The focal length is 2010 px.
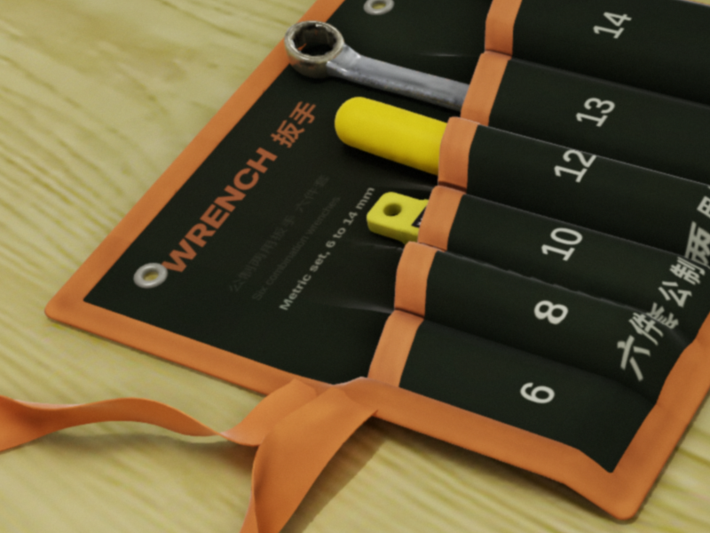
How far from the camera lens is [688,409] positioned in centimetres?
57.5

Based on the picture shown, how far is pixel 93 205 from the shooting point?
681mm

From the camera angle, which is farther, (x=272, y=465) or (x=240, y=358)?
(x=240, y=358)

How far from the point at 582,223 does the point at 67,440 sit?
0.172 m

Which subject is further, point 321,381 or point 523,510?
point 321,381

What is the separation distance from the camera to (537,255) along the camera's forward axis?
0.612 meters

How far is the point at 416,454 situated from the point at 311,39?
195 mm

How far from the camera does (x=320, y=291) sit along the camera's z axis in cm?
63.2

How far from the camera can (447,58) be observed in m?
0.702

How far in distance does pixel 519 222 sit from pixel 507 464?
8.6cm

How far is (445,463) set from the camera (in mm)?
577

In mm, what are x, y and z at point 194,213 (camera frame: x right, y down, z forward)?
(-53, -18, 668)

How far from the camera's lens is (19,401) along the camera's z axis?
0.593 meters

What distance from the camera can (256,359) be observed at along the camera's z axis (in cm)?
61.5

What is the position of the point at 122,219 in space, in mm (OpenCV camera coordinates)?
(-78, -16, 670)

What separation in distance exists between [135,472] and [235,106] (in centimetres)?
16.4

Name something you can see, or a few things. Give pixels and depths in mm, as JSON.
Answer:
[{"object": "yellow screwdriver", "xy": [375, 127], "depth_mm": 661}, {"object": "silver combination wrench", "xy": [323, 66], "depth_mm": 703}]

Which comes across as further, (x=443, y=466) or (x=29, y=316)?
(x=29, y=316)
